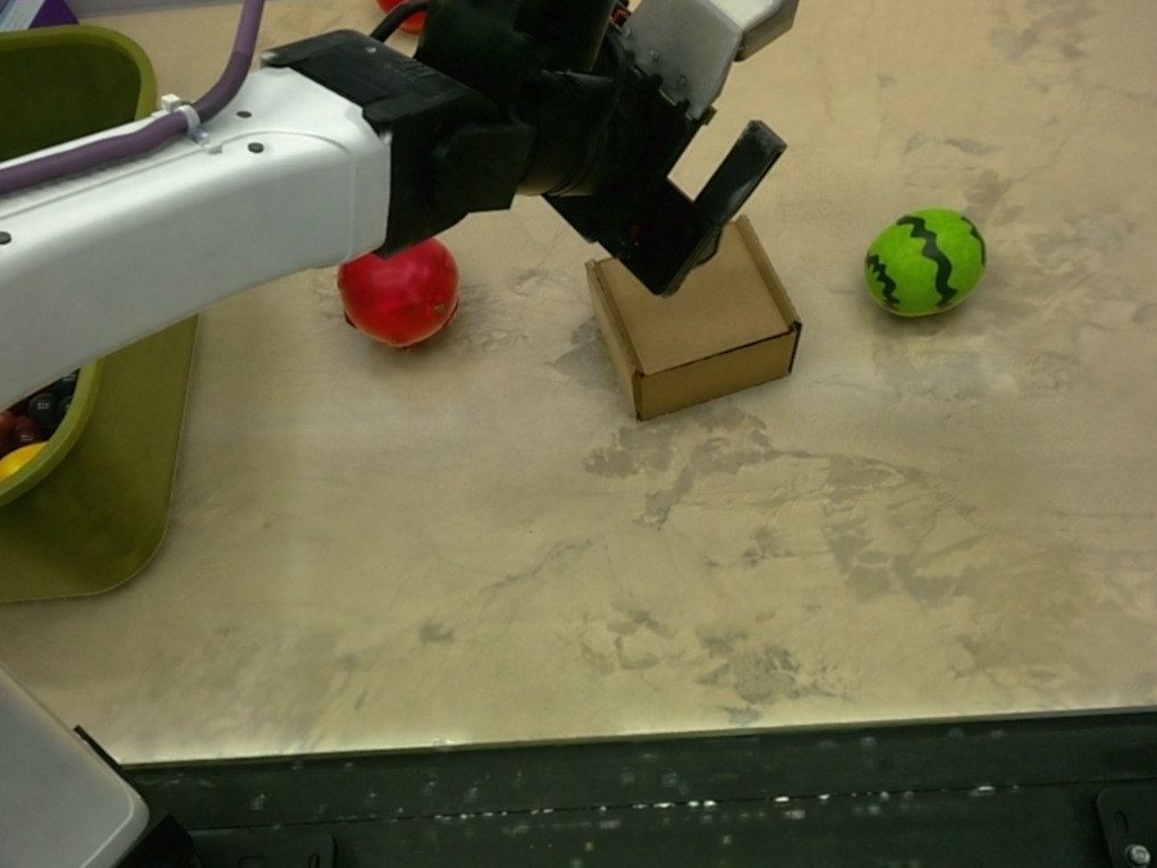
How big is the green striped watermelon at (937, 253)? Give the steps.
Physical span ~ 8.1 cm
Endpoints: (875, 300), (975, 225)
Span in the image = sqrt((975 - 875)**2 + (300 - 225)**2) = 125 px
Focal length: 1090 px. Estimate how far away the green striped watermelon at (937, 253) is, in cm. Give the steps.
Depth = focal length * physical span / span in the image = 1090 * 8.1 / 125 = 70.6 cm
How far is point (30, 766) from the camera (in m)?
0.41
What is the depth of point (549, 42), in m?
0.44
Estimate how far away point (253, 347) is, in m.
0.82
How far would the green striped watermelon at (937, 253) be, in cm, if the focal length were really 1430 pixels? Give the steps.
Depth = focal length * physical span / span in the image = 1430 * 8.1 / 125 = 92.7 cm
